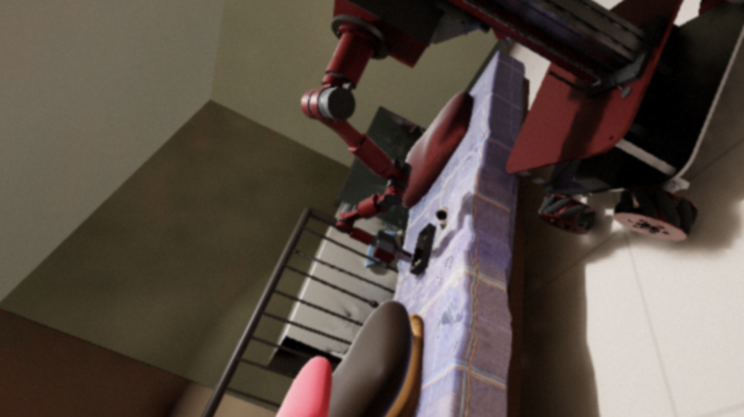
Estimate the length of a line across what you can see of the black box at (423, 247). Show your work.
True size ≈ 22.2 cm
Opposite edges: (417, 275), (429, 222)
Size in pixels = sqrt((429 - 417)^2 + (275 - 222)^2) = 54 px
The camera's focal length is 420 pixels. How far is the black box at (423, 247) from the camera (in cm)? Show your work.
Depth = focal length * true size / size in pixels = 420 * 22.2 / 54 = 172.7 cm
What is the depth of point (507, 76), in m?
1.975
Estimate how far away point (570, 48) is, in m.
1.063
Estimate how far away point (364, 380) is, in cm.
111.3
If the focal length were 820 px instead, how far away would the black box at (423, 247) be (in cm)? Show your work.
Depth = focal length * true size / size in pixels = 820 * 22.2 / 54 = 337.1 cm
